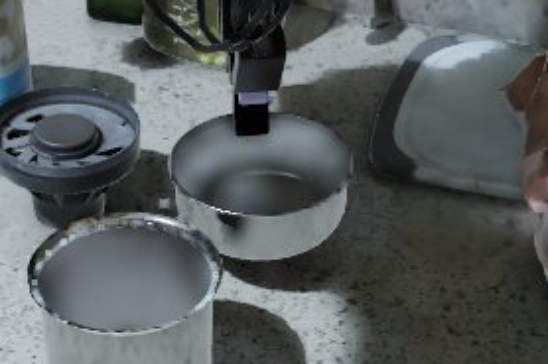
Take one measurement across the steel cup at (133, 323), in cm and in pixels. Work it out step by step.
Actual span ~ 9.0 cm
Opposite edges: (43, 323), (212, 323)
Span in pixels = 212 - 43 = 169 px
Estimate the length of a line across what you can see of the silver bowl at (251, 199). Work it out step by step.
Actual span ~ 10.2 cm
Opposite edges: (173, 184), (346, 184)
Span in pixels = 346 - 173 = 173 px
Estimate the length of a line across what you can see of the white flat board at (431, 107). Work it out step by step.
Actual span ~ 9.9 cm
Opposite edges: (382, 99), (520, 122)
Span in pixels = sqrt((520 - 382)**2 + (122 - 99)**2) = 140 px
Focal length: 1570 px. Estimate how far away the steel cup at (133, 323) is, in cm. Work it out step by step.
Distance = focal length * actual span / span in pixels = 1570 * 9.0 / 169 = 83.6 cm
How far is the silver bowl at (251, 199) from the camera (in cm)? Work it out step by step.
Distance = focal length * actual span / span in pixels = 1570 * 10.2 / 173 = 92.6 cm
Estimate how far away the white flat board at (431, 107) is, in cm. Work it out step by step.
Distance = focal length * actual span / span in pixels = 1570 * 9.9 / 140 = 111.0 cm
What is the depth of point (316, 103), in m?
1.133
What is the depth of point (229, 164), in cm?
100.5
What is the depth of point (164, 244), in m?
0.884
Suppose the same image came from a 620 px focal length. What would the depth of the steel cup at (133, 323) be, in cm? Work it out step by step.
Distance = focal length * actual span / span in pixels = 620 * 9.0 / 169 = 33.0 cm
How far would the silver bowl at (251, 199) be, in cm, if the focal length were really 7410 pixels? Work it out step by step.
Distance = focal length * actual span / span in pixels = 7410 * 10.2 / 173 = 436.9 cm
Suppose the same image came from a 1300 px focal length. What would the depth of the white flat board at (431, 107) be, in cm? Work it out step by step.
Distance = focal length * actual span / span in pixels = 1300 * 9.9 / 140 = 91.9 cm
